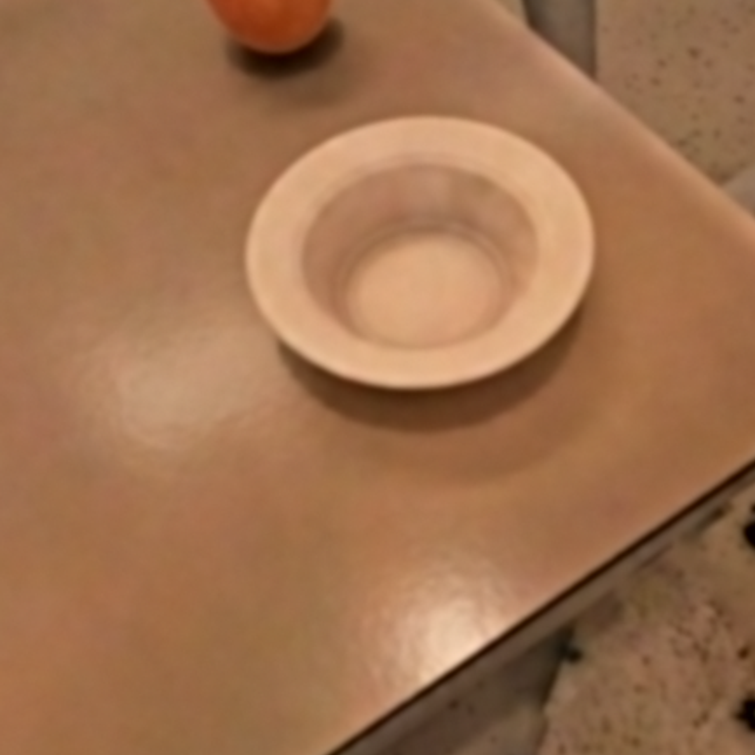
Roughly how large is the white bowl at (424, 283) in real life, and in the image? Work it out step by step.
Actual size ≈ 15.3 cm
Edge pixels: (245, 251), (592, 251)
Apparent size = 592 - 245 = 347 px
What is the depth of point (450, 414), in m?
0.268
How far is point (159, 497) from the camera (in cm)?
25.8
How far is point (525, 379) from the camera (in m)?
0.274
